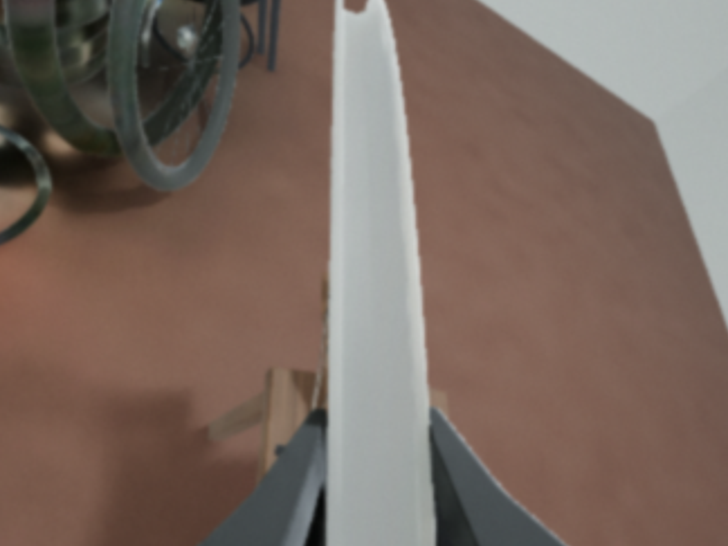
[INFO] distance camera to the point at (387,171): 13.1 cm.
[INFO] the point at (369,187) depth estimate: 13.0 cm.
[INFO] more distant of the point at (347,302) / the point at (205,153): The point at (205,153).
[INFO] the point at (115,75) depth value: 80.8 cm.
